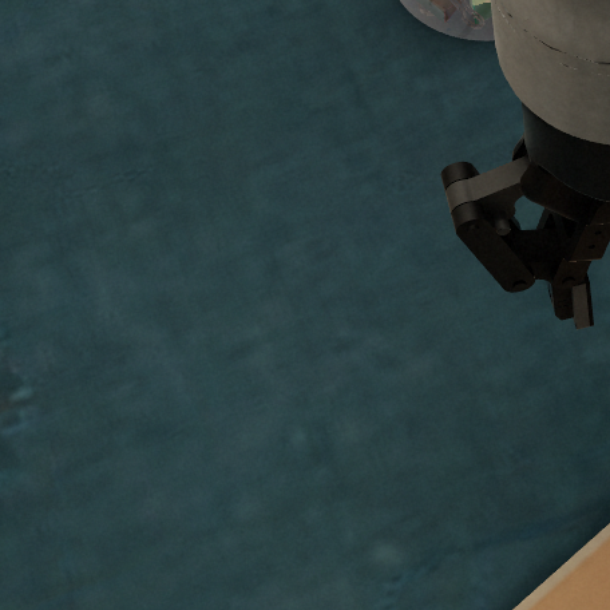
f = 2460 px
Question: Please report the distance between the lens and the surface at 517,253. No need to be exact.
Answer: ~87 cm.

Question: Depth estimate for the surface at 597,179, please. No need to be exact.
Answer: ~80 cm.

Question: Checking: how far is the surface at 547,79 from my camera right now? No need to be exact.
Answer: ~75 cm.

Question: Tell me the distance from the viewpoint to the surface at 460,189. No need to be exact.
Answer: ~85 cm.

Question: The surface at 509,66 is how far from the camera? No need to be exact.
Answer: ~77 cm.

Question: Depth reading at the surface at 530,139? No need to be exact.
Answer: ~82 cm.

